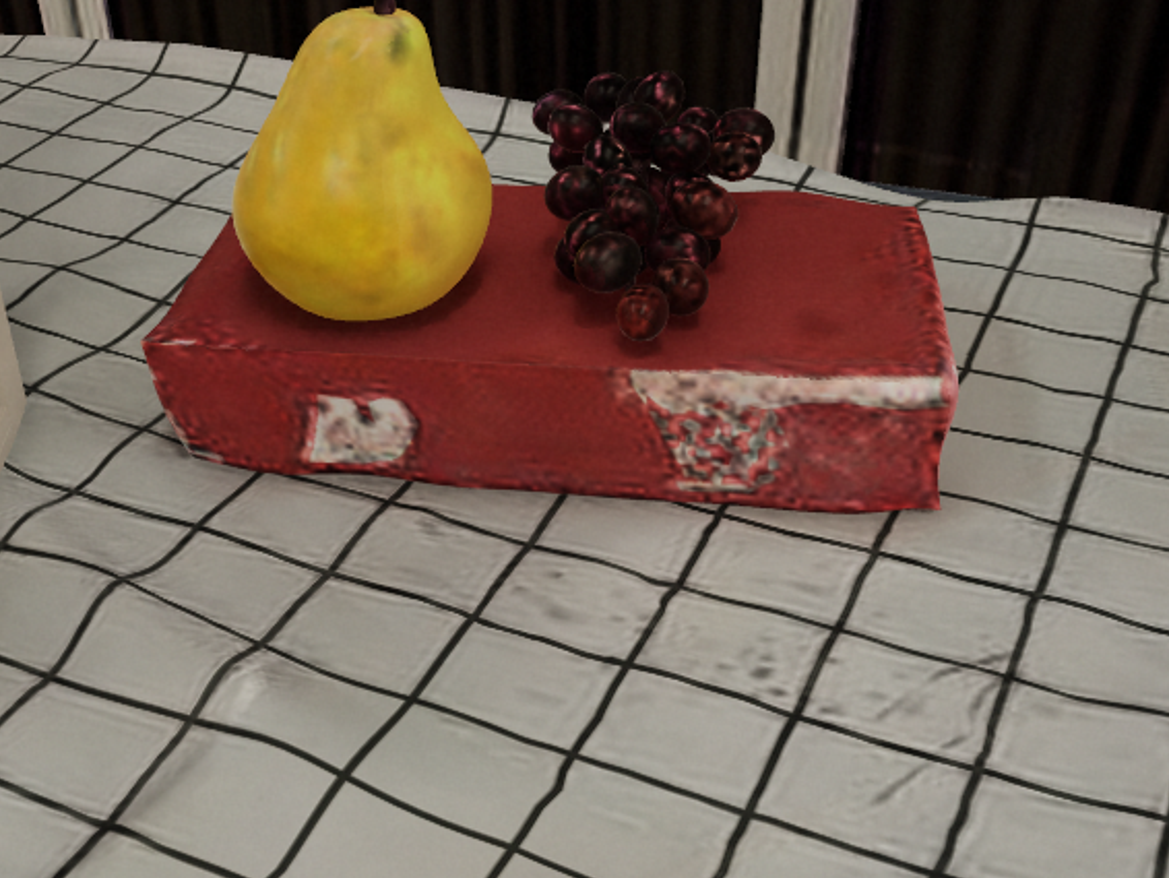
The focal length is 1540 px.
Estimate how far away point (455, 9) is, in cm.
95.6
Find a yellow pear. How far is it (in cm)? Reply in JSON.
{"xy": [337, 168], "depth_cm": 42.7}
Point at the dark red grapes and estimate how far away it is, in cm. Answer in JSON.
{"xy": [595, 184], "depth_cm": 47.8}
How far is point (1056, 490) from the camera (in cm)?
48.1
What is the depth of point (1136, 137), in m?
0.831
